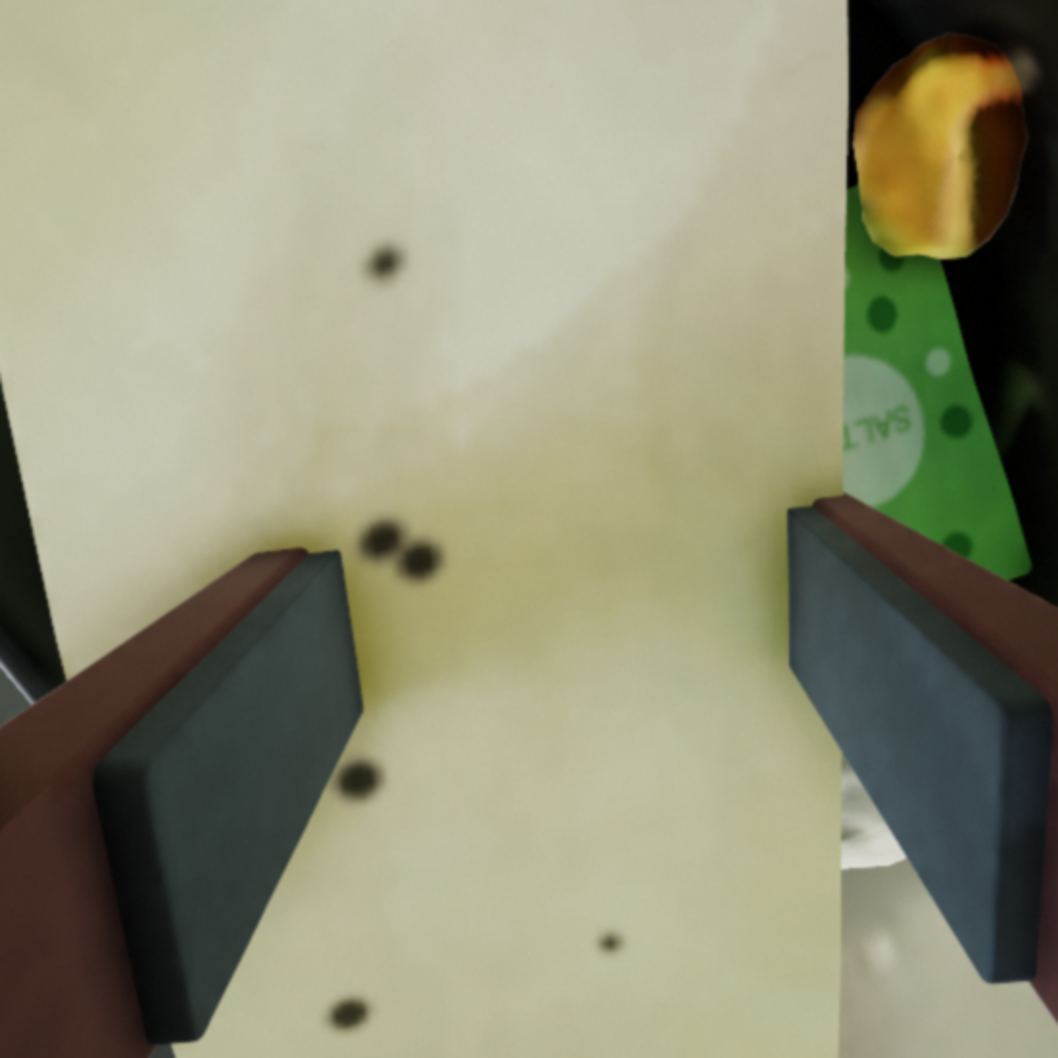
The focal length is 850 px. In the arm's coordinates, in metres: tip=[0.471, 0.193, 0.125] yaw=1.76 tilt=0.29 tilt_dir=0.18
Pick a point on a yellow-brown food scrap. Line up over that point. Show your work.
Yellow-brown food scrap: pixel (972, 137)
Where the gripper would land: (561, 301)
Gap right in the picture ≈ 0.091 m
Gap up in the picture ≈ 0.036 m
Picture right, in the arm's axes = (cos(yaw), sin(yaw)) = (cos(1.76), sin(1.76)) = (-0.188, 0.982)
Picture up, in the arm's axes = (-sin(yaw), cos(yaw)) = (-0.982, -0.188)
Move = gap right * picture right + gap up * picture up = 0.091 * (-0.188, 0.982) + 0.036 * (-0.982, -0.188) = (-0.052, 0.083) m
Goal = tip + move = (0.471, 0.193) + (-0.052, 0.083) = (0.419, 0.276) m
Distance to move = sqrt((-0.052)^2 + 0.083^2) = 0.098 m
Lined up to begin with (within 0.02 m)? 0.098 >= 0.02, so no
